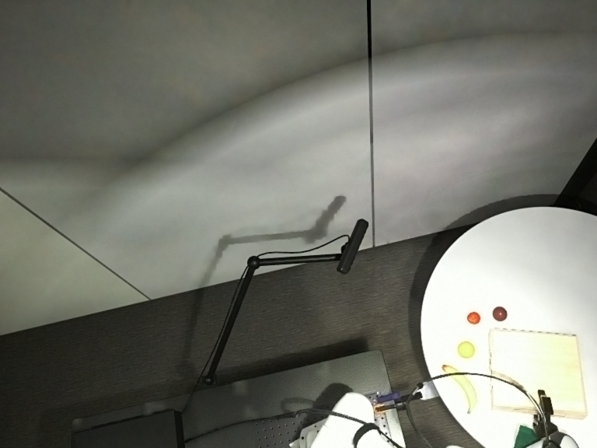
lens-to-yellow banana seen at (461, 379) distance - 2.00 m.
the spot at pixel (277, 274) depth - 3.06 m.
the spot at pixel (535, 110) camera range - 2.09 m.
the spot at pixel (519, 39) depth value - 1.70 m.
depth at the spot at pixel (507, 101) - 2.00 m.
